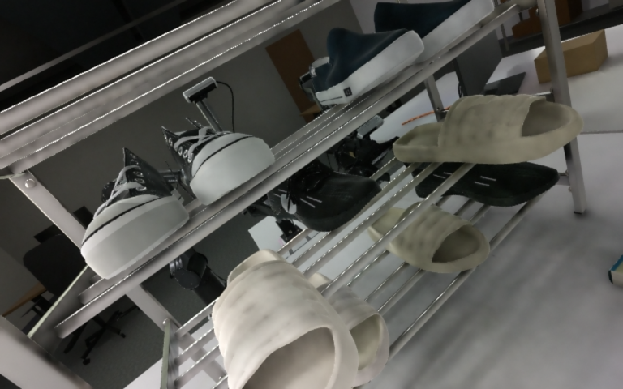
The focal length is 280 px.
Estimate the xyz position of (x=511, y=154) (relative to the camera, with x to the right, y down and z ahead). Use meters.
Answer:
(0.238, -0.048, 0.339)

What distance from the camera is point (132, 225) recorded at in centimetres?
22.4

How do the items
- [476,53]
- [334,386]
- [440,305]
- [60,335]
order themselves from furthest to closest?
[476,53] → [440,305] → [60,335] → [334,386]

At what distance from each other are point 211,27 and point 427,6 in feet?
0.968

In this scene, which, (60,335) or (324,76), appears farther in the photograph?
(324,76)

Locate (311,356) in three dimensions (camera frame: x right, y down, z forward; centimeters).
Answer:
(0.0, 14.1, 24.6)

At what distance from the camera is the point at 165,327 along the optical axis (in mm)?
423

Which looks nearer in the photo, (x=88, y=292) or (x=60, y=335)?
(x=60, y=335)

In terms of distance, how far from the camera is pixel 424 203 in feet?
1.206

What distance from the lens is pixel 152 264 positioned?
0.243 m

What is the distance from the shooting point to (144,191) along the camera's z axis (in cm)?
28.1

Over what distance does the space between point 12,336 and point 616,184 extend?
0.810 m

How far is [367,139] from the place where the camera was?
778 mm

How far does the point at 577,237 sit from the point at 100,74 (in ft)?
2.150

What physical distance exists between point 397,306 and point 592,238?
32.4cm

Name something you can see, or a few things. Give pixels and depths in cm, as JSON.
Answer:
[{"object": "black canvas shoe", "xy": [203, 157], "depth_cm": 25.0}, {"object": "navy blue slip-on shoe", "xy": [356, 61], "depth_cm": 34.4}, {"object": "beige slide sandal", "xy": [461, 134], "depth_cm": 37.3}]

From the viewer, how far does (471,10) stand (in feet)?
1.079

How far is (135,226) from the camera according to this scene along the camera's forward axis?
0.225 meters
